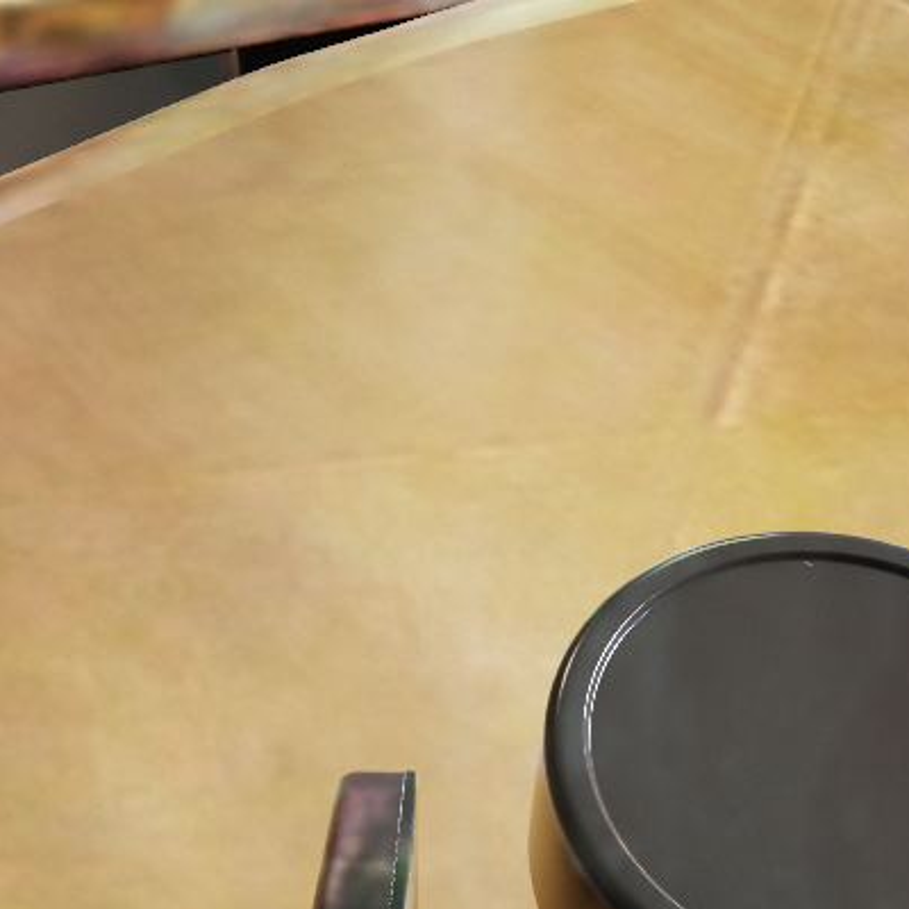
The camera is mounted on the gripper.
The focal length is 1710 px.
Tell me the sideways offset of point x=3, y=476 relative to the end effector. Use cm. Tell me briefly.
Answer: Relative to the jaws, the side-to-side position of point x=3, y=476 is 11.7cm left.
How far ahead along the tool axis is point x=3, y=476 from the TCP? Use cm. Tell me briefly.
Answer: Along the gripper's pointing direction, point x=3, y=476 lies ahead of the fingertips by 14.9cm.
